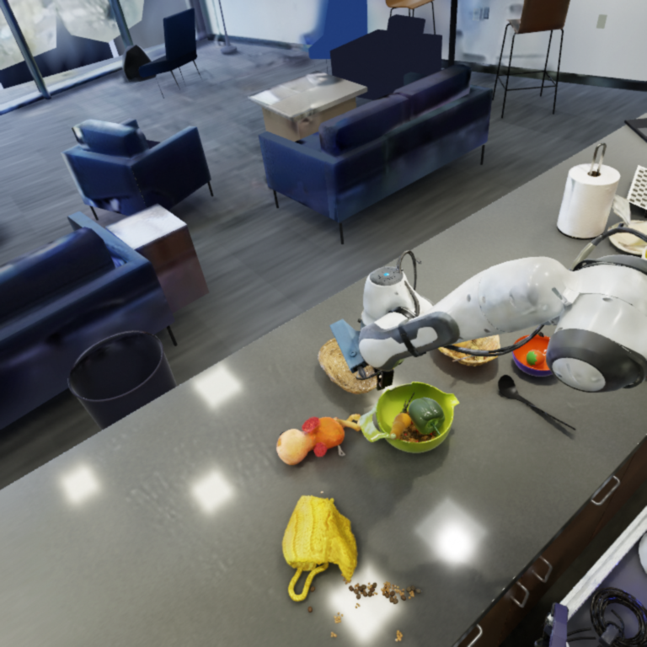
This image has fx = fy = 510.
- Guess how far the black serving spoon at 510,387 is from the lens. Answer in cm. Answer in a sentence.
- Along the camera's viewing axis, the black serving spoon at 510,387 is 136 cm out.
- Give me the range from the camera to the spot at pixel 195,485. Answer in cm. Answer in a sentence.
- From where the picture was taken, the spot at pixel 195,485 is about 125 cm away.
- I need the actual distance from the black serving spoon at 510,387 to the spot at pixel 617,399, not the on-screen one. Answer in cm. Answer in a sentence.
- Measured point to point, the black serving spoon at 510,387 and the spot at pixel 617,399 are 26 cm apart.
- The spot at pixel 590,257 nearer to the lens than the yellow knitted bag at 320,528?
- no
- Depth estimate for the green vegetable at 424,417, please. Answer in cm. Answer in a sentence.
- In this image, the depth of the green vegetable at 424,417 is roughly 122 cm.
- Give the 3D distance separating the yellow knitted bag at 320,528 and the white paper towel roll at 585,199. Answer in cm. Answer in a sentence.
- From the yellow knitted bag at 320,528 to the white paper towel roll at 585,199 it is 139 cm.
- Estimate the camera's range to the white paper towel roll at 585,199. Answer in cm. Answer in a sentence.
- The depth at the white paper towel roll at 585,199 is 172 cm.
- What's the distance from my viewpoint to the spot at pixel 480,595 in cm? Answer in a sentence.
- The spot at pixel 480,595 is at a depth of 100 cm.
